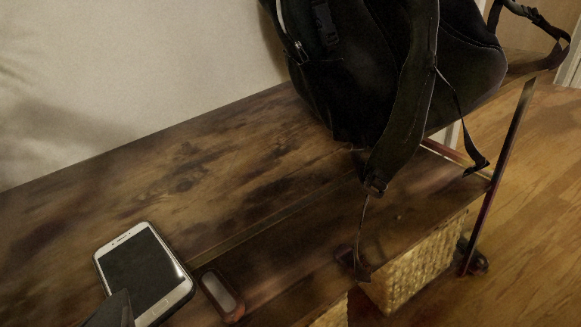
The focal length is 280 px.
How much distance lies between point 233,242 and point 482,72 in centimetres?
44.2

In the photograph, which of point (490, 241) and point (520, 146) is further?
point (520, 146)

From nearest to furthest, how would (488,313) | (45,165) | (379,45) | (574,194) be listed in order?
(379,45) → (45,165) → (488,313) → (574,194)

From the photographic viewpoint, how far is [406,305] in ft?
2.847

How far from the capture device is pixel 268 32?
24.37 inches

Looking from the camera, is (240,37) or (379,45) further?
(240,37)

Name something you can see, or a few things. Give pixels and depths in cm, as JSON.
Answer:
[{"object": "black backpack", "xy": [370, 65], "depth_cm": 41.4}]

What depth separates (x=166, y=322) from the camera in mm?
587

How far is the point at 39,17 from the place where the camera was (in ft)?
1.411

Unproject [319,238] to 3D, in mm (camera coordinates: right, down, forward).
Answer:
(71, 183, 689)

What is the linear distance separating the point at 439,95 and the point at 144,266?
1.448ft

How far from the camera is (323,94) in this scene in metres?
0.412

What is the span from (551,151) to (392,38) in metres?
1.487

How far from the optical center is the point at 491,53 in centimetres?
45.5

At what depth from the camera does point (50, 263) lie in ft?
1.108

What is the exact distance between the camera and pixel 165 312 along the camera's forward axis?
25.5cm

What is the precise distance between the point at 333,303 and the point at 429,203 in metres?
0.342

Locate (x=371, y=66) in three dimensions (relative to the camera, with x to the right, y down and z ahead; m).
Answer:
(0.118, -0.141, 0.414)
